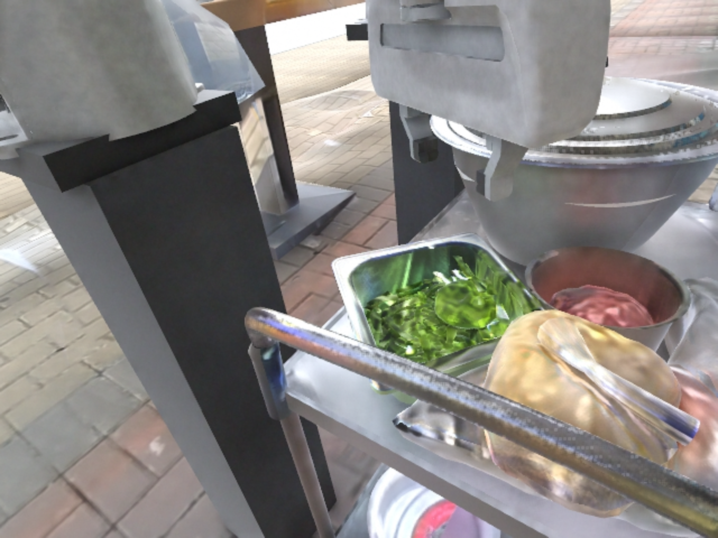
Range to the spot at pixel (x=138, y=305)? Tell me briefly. Estimated at 385 millimeters.
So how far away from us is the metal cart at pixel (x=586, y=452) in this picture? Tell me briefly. Approximately 189 millimeters.
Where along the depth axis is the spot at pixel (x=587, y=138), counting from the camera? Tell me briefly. Close to 364 millimeters.
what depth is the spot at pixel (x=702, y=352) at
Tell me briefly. Maybe 291 millimeters.
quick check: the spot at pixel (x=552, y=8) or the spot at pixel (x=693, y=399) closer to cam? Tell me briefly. Should be the spot at pixel (x=552, y=8).
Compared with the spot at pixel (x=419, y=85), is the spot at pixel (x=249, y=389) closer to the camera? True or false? false
